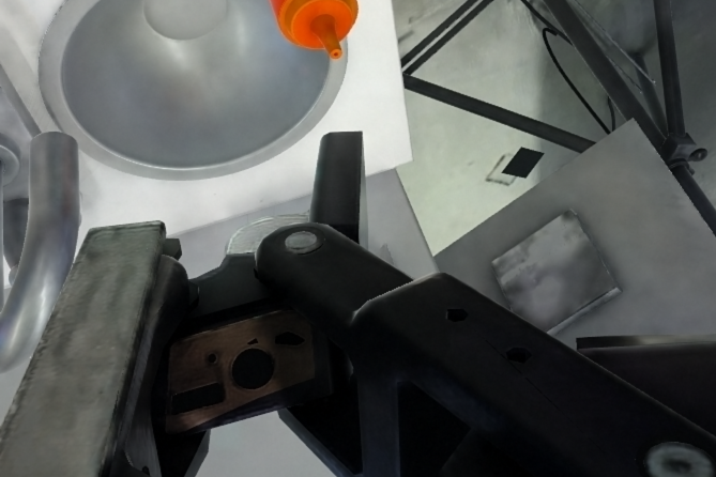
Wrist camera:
I need to move sideways to line up with point column 66, row 175, and the move is 6 inches left.
With respect to the gripper tips, the lateral displacement of point column 11, row 117 is 9 inches left.
In this image, the depth of point column 11, row 117 is roughly 17 inches.
